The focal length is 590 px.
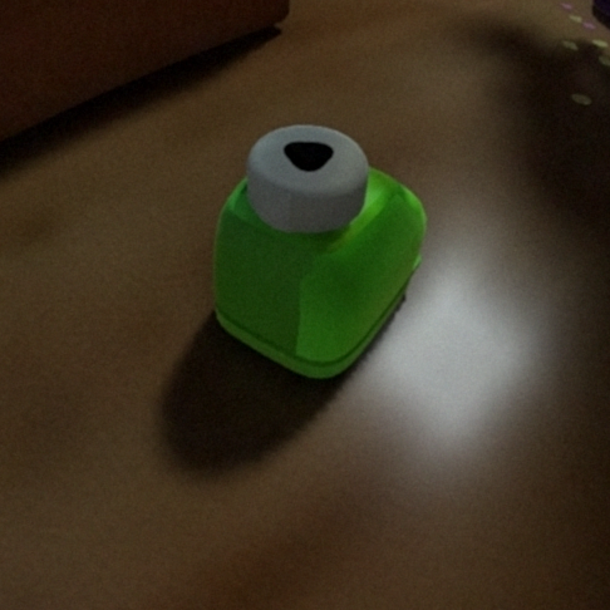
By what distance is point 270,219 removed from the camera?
72mm

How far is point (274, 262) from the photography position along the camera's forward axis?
74 mm

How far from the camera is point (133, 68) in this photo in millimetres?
136

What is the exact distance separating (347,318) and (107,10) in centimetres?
9.6

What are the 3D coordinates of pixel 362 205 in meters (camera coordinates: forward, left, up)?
(0.074, -0.007, 0.012)

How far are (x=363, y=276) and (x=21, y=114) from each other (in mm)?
94

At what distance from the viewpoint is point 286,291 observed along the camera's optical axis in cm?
7.7

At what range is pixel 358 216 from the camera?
2.91 inches

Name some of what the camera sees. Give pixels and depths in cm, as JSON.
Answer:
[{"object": "green craft punch", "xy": [324, 239], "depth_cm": 7.1}]

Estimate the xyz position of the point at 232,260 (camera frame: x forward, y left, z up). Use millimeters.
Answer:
(79, 10, 6)

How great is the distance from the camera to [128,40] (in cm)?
12.9

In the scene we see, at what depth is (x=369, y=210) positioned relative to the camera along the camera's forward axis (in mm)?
75

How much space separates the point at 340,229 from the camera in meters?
0.072

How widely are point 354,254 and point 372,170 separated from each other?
0.015m

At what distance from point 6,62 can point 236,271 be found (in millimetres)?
79
